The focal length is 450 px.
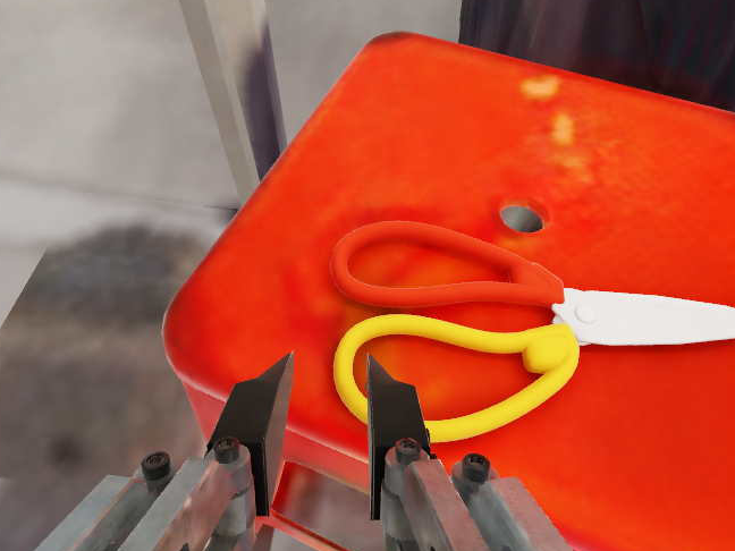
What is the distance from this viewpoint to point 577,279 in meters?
0.21

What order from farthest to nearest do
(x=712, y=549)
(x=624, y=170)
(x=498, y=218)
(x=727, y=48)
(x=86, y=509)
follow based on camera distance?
(x=727, y=48) → (x=624, y=170) → (x=498, y=218) → (x=712, y=549) → (x=86, y=509)

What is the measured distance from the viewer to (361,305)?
199mm

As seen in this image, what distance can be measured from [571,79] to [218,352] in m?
0.27

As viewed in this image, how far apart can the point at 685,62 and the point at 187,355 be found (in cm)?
33.6

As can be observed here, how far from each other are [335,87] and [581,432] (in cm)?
22.9

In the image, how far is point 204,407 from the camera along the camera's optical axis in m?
0.22

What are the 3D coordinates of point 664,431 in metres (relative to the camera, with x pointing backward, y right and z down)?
(-0.177, 0.113, 0.059)

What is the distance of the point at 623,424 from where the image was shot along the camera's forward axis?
0.18m

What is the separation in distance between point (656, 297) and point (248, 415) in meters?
0.18

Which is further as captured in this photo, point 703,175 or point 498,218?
point 703,175

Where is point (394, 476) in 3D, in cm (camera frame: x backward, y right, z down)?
(-8.9, 0.5, 4.0)

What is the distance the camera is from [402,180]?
0.24 meters

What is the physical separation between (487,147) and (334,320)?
0.14 m

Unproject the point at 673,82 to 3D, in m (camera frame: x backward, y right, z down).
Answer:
(-0.296, 0.194, -0.123)

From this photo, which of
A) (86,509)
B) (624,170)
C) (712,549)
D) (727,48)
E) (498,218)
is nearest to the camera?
(86,509)

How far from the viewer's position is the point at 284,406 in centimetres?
13.1

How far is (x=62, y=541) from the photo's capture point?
6.2 cm

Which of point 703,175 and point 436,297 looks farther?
point 703,175

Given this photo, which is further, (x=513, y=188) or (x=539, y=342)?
(x=513, y=188)

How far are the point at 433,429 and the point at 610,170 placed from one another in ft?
0.58

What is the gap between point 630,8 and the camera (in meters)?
0.28

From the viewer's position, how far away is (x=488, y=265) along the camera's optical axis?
21.3 centimetres
